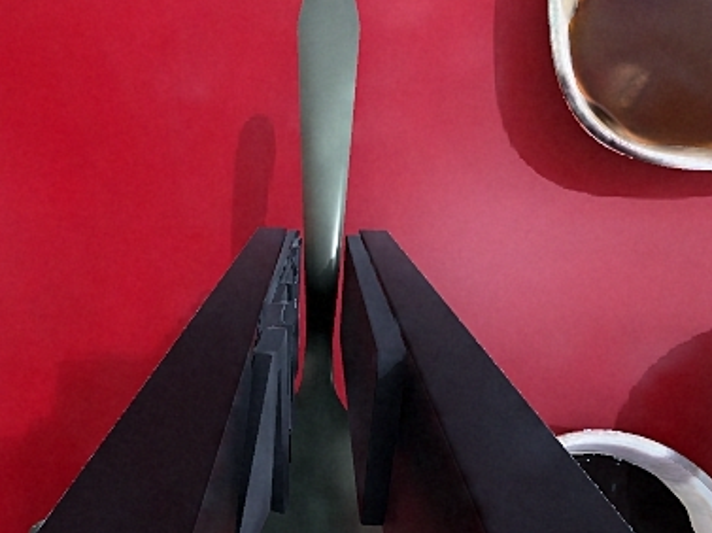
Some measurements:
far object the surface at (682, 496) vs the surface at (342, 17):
The surface at (682, 496)
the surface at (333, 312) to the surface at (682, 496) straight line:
14.1 cm
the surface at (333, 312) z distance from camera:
7.7 cm
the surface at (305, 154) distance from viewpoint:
8.0 cm
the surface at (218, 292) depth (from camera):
4.4 cm
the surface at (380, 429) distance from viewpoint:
4.1 cm
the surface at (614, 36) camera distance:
15.5 cm
